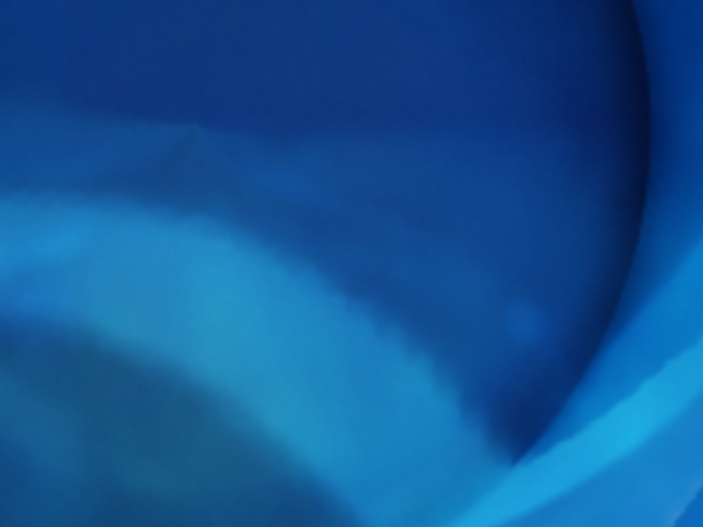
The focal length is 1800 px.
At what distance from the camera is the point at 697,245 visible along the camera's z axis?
22.5 centimetres

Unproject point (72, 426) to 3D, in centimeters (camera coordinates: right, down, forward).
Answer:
(-3.9, 2.3, 25.7)

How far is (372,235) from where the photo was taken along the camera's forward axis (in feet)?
0.847

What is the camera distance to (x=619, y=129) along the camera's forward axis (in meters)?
0.258

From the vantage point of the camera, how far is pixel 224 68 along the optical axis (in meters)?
0.259

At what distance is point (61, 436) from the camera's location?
0.256 meters

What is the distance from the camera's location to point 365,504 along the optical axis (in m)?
0.256

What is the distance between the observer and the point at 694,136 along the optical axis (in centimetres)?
23.5

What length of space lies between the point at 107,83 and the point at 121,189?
0.015 metres

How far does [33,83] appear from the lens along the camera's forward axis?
0.851ft

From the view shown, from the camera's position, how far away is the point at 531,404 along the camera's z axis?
0.841 ft

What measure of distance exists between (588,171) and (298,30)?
0.153 ft

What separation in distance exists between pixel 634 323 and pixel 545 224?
2.3 cm

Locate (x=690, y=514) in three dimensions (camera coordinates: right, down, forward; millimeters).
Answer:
(33, 24, 173)

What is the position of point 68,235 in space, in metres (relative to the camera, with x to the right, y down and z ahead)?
(-0.040, -0.004, 0.258)

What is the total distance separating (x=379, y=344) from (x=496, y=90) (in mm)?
40
